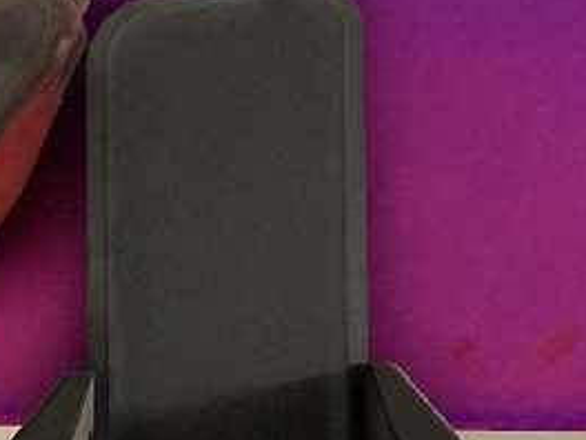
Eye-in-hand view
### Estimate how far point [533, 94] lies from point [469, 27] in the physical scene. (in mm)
11 mm

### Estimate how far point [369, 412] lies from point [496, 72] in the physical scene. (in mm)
48 mm

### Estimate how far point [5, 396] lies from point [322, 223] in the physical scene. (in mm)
44 mm

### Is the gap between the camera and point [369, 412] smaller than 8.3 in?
Yep

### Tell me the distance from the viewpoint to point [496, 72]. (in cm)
12.8 cm

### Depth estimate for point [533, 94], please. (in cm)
12.8 cm

